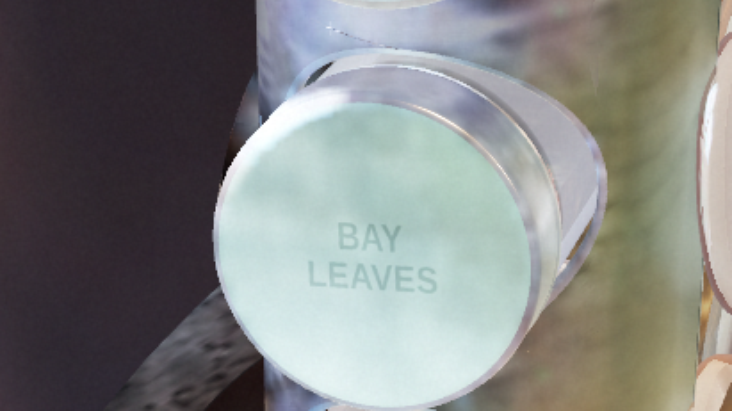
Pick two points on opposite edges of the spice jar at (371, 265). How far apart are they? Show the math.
Real size: about 4.8 cm
Edges: (306, 389), (475, 69)
Apparent size = sqrt((475 - 306)^2 + (389 - 69)^2) = 362 px
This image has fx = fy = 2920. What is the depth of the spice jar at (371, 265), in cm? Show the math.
Distance = focal length * real size / apparent size = 2920 * 4.8 / 362 = 38.7 cm
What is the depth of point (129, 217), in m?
0.597
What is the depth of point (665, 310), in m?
0.423
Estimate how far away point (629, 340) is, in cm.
41.9
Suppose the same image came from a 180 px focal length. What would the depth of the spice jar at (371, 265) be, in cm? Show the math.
Distance = focal length * real size / apparent size = 180 * 4.8 / 362 = 2.4 cm
